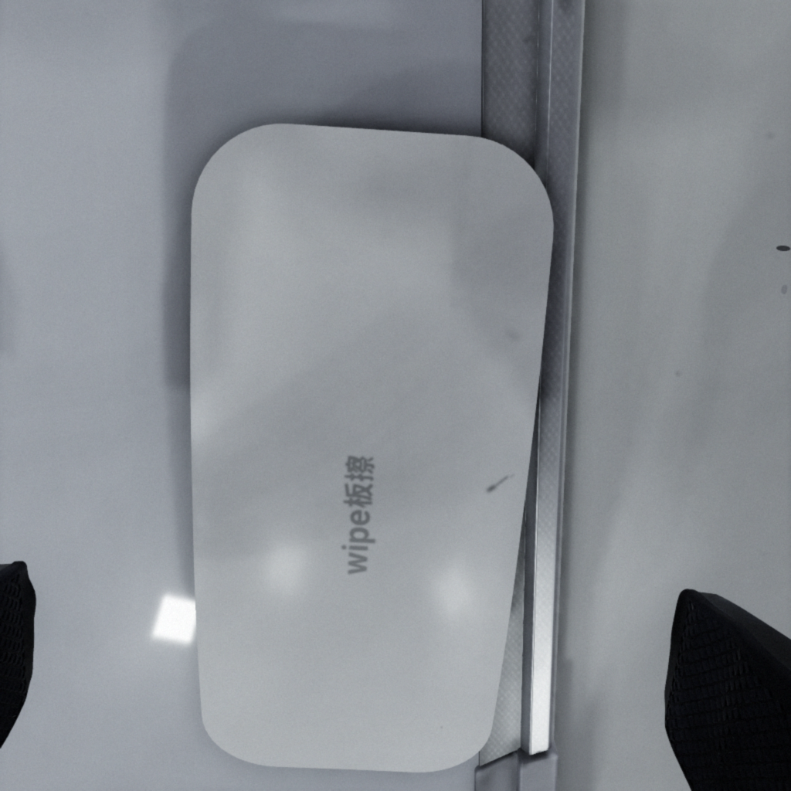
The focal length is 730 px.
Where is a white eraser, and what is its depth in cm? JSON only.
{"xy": [300, 487], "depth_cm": 12.7}
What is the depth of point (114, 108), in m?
0.137
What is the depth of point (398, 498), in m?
0.128
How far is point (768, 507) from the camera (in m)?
0.179
